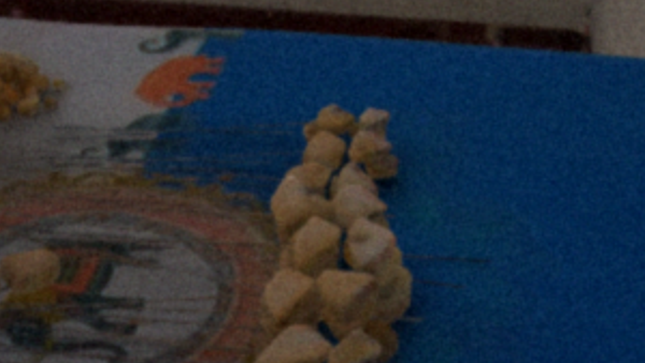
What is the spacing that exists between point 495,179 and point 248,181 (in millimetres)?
179

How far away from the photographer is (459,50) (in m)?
1.084

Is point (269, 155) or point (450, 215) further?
point (269, 155)

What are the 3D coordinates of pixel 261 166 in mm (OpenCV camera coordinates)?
(-45, -11, 949)

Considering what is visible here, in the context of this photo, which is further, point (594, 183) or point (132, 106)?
point (132, 106)

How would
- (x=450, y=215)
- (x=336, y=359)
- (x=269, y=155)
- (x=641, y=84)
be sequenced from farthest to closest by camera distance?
(x=641, y=84) → (x=269, y=155) → (x=450, y=215) → (x=336, y=359)

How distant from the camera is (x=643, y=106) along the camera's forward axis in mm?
1013

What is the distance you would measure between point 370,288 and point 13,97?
0.393 meters

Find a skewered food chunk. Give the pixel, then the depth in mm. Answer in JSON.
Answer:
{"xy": [364, 245], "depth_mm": 776}

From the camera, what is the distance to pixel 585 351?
78.6cm

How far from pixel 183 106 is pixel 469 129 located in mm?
223

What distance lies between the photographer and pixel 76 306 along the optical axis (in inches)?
30.97

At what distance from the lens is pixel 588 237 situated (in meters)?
0.878

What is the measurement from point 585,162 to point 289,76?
0.833 ft

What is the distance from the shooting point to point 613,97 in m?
1.023

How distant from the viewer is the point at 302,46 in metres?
1.091

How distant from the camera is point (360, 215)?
809mm

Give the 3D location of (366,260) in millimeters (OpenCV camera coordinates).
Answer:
(26, 47, 767)
